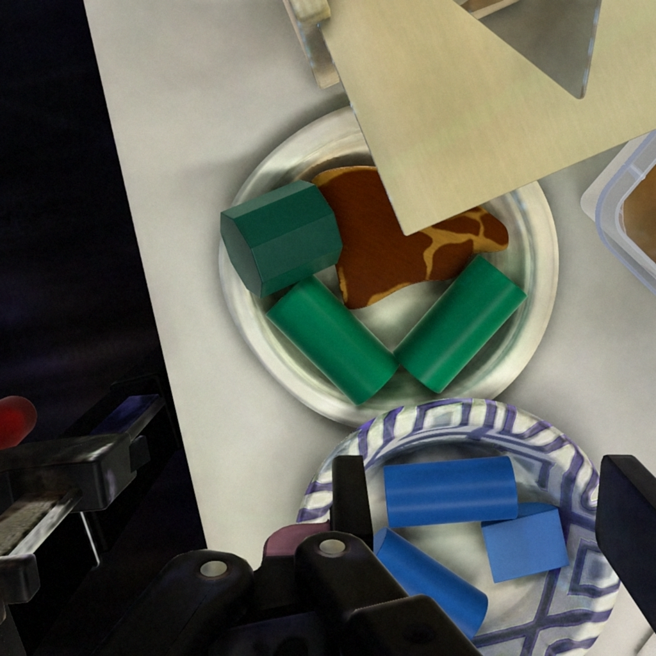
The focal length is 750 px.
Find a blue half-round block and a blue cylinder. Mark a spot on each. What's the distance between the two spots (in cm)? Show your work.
Blue half-round block: at (527, 551), depth ≈ 35.6 cm
Blue cylinder: at (419, 495), depth ≈ 34.5 cm
Gap across the image ≈ 6.0 cm
Depth gap = 35.6 − 34.5 = 1.1 cm
Distance = √(gap across the image² + depth gap²) = √(6.0² + 1.1²) = 6.1 cm
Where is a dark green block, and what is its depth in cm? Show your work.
Pixel: (298, 246)
Edges: (264, 194), (300, 280)
Size in the image = √((300 − 264)² + (280 − 194)²) = 93 px
Real size ≈ 4.0 cm
Distance = focal length × real size ÷ size in the image = 750 × 4.0 ÷ 93 = 32.3 cm
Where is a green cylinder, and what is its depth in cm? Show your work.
Pixel: (325, 317)
Edges: (287, 292), (381, 387)
Size in the image = √((381 − 287)² + (387 − 292)²) = 134 px
Real size ≈ 6.0 cm
Distance = focal length × real size ÷ size in the image = 750 × 6.0 ÷ 134 = 33.6 cm
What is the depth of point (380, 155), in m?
0.222
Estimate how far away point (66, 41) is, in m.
1.065
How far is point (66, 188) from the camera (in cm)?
110.2
